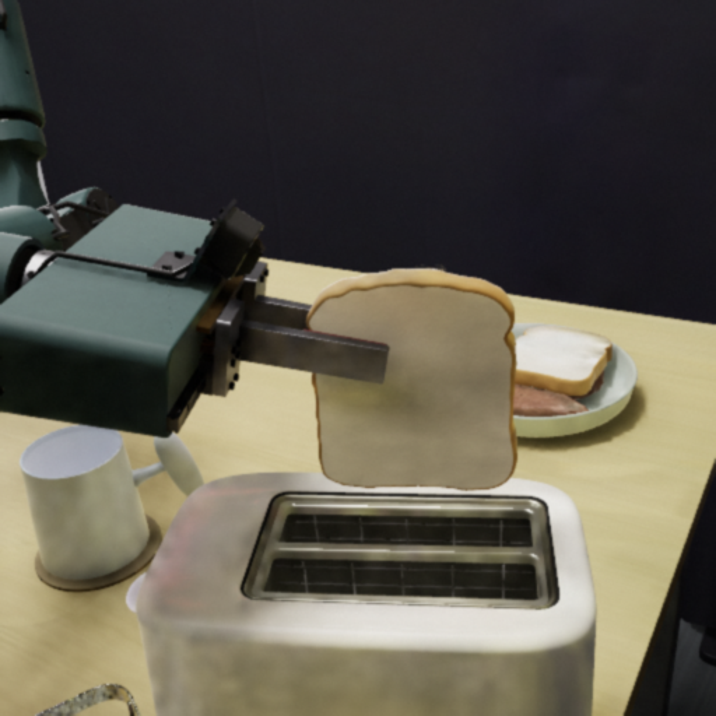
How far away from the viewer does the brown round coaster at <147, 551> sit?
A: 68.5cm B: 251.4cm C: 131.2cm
A
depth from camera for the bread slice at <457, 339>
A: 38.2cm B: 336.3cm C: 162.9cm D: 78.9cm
A
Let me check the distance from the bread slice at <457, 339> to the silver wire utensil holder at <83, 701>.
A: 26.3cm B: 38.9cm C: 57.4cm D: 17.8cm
A
